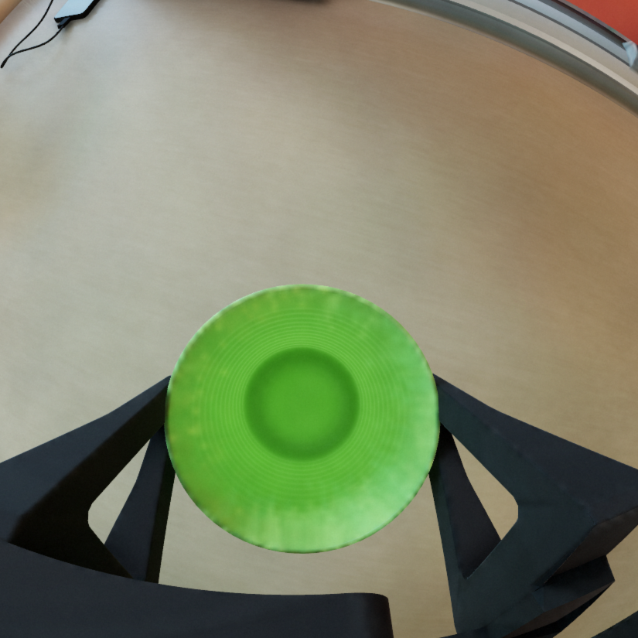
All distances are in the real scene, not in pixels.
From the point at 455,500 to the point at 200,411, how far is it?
0.08m

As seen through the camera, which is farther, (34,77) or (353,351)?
(34,77)

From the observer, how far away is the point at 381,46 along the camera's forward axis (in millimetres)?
336

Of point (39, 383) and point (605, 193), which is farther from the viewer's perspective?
point (605, 193)

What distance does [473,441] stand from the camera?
81 mm

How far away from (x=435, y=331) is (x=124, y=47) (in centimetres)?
45.3

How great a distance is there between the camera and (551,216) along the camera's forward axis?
313 mm

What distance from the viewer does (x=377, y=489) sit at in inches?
4.52

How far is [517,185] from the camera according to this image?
1.036 feet

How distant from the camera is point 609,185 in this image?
328mm

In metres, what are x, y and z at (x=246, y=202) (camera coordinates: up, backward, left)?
(0.095, -0.296, 0.059)

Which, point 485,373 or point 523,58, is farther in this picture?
point 523,58

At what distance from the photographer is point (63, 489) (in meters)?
0.05

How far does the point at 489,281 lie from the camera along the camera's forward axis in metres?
0.30

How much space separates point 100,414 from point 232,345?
0.21 m

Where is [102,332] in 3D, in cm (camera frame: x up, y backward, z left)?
(-1.3, -27.2, 17.3)

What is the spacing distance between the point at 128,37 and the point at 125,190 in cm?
23.0
